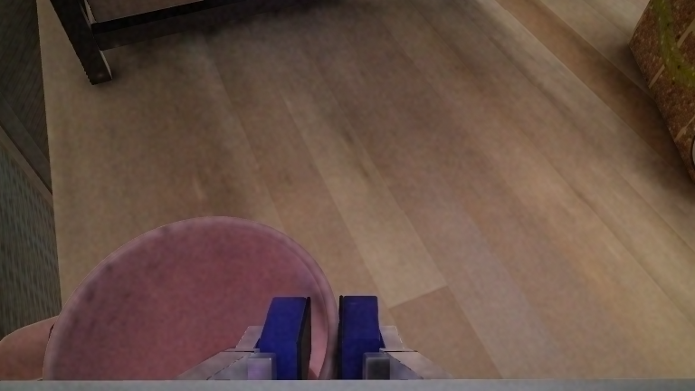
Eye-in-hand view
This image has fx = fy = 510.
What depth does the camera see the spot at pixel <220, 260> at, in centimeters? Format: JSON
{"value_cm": 17.8}
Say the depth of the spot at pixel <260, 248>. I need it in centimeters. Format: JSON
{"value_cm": 16.8}
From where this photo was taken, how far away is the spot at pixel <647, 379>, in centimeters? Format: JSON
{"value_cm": 9.6}
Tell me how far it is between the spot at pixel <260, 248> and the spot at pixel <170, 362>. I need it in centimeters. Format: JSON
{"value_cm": 7.7}
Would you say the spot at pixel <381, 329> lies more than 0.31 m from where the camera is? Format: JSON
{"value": false}
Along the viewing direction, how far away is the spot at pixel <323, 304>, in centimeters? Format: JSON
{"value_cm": 14.8}
